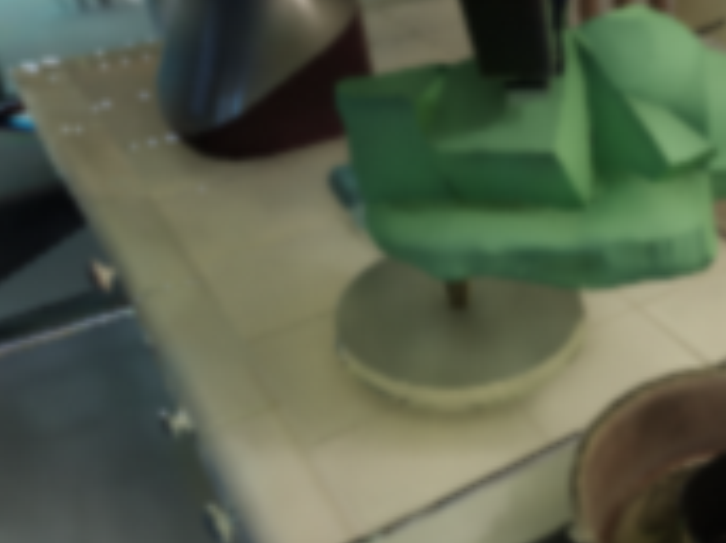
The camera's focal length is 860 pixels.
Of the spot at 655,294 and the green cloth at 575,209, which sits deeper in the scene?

The spot at 655,294

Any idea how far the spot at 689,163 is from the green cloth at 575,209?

4.8 centimeters

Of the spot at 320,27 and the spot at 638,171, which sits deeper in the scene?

The spot at 320,27

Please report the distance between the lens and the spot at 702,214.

31.5 centimeters

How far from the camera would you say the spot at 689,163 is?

32.0 centimeters

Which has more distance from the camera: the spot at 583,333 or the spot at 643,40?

The spot at 583,333

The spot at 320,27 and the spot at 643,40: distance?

48.5 centimeters

